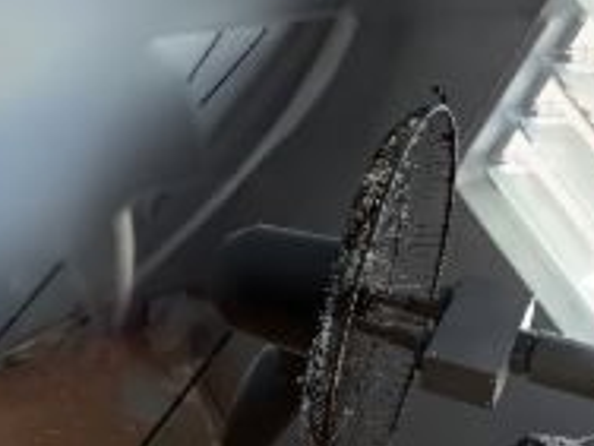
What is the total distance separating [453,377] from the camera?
218.5cm

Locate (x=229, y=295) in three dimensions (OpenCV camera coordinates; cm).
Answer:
(-6.6, 7.1, 224.7)

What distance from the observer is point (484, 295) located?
227.0 centimetres

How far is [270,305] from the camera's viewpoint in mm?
2234

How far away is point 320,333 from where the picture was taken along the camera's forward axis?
7.007 feet

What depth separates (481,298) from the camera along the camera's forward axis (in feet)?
7.432

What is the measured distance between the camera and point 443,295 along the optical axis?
226.8cm

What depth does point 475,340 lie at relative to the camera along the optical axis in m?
2.209

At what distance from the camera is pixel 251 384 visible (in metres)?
2.334

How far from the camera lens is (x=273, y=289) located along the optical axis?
2231 millimetres
